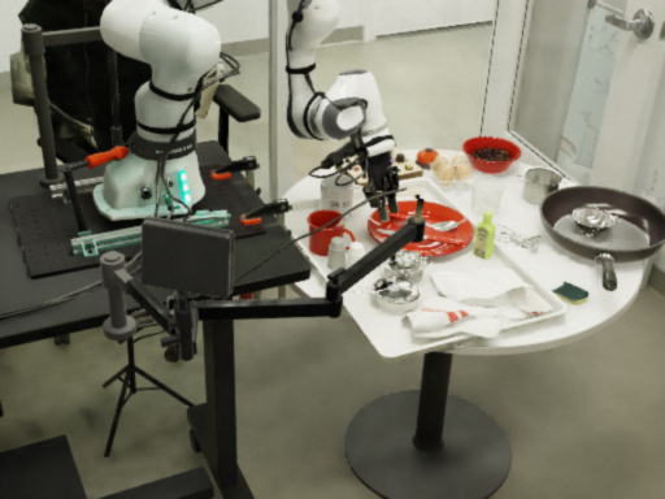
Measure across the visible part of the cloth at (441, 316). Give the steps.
Real span ≈ 22.0 cm
Opposite edges: (403, 316), (506, 318)
Span in pixels = √((506 − 403)² + (318 − 316)²) = 103 px
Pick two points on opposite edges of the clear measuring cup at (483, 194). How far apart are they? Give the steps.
Real span ≈ 11.9 cm
Opposite edges: (457, 183), (499, 202)
Span in pixels = √((499 − 457)² + (202 − 183)²) = 46 px
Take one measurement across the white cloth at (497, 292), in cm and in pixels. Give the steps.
Real span ≈ 22.9 cm
Opposite edges: (436, 289), (540, 295)
Span in pixels = √((540 − 436)² + (295 − 289)²) = 104 px
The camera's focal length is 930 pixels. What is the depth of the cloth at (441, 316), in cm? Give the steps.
Distance from the camera = focal length × real span ÷ span in pixels = 930 × 22.0 ÷ 103 = 198.6 cm
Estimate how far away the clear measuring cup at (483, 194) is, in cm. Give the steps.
Distance from the camera = focal length × real span ÷ span in pixels = 930 × 11.9 ÷ 46 = 240.6 cm
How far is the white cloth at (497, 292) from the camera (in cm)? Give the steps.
Distance from the camera = focal length × real span ÷ span in pixels = 930 × 22.9 ÷ 104 = 204.8 cm
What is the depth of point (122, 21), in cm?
170.2
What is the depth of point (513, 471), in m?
2.615
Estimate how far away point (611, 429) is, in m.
2.772
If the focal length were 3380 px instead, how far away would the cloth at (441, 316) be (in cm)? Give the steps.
Distance from the camera = focal length × real span ÷ span in pixels = 3380 × 22.0 ÷ 103 = 721.9 cm
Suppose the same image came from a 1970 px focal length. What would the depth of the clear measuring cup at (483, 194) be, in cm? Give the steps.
Distance from the camera = focal length × real span ÷ span in pixels = 1970 × 11.9 ÷ 46 = 509.6 cm
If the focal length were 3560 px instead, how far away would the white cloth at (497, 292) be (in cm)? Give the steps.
Distance from the camera = focal length × real span ÷ span in pixels = 3560 × 22.9 ÷ 104 = 783.9 cm
